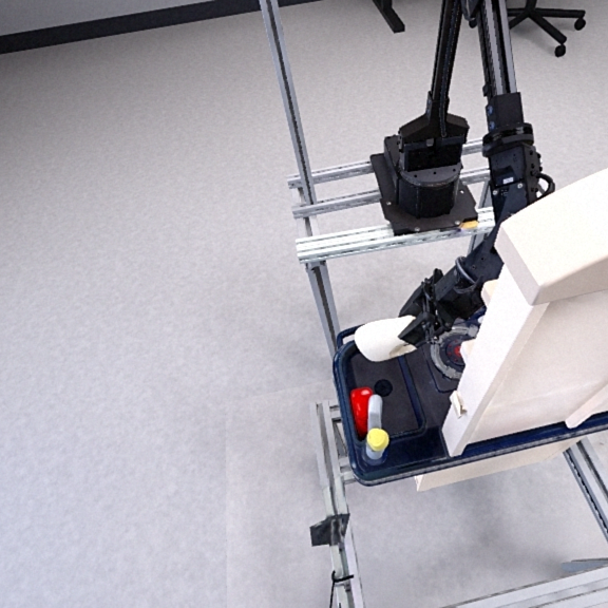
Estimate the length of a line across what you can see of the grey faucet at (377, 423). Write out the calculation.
Physical size ≈ 7.1 cm
Edge pixels: (377, 394), (377, 459)
Size in pixels = 459 - 394 = 65 px
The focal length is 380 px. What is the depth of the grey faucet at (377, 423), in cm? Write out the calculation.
Distance from the camera = focal length × physical size / size in pixels = 380 × 7.1 / 65 = 41.5 cm
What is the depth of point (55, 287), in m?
1.365
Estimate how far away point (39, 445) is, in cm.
103.8
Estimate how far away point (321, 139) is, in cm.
176.8
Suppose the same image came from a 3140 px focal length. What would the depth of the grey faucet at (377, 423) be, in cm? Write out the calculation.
Distance from the camera = focal length × physical size / size in pixels = 3140 × 7.1 / 65 = 343.0 cm
